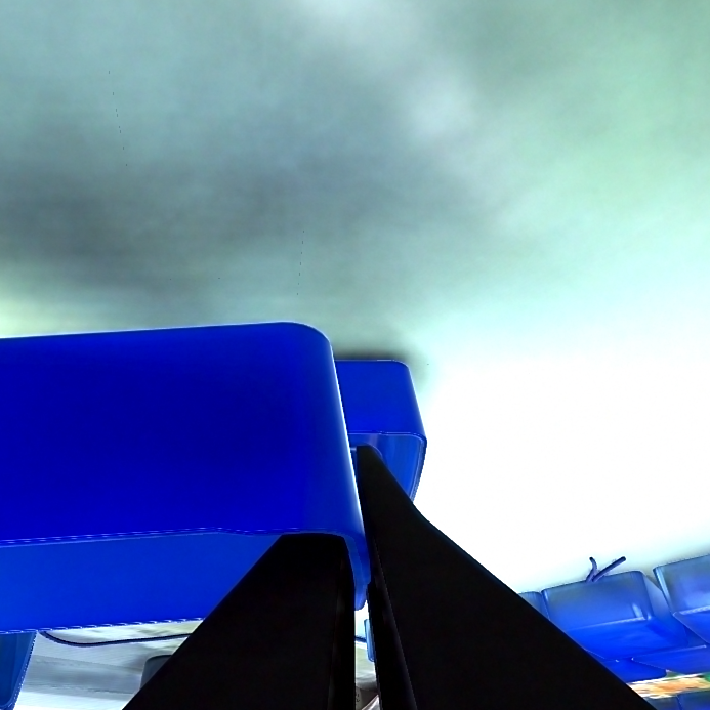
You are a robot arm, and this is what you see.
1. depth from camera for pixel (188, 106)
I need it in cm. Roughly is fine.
The depth is 13 centimetres.
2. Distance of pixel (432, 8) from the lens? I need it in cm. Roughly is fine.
About 11 centimetres from the camera.
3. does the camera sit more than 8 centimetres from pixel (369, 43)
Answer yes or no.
yes
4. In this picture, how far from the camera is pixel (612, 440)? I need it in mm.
About 255 millimetres from the camera.
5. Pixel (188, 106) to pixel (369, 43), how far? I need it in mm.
Just about 43 millimetres.
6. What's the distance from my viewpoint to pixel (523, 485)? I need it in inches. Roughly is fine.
Its depth is about 11 inches.
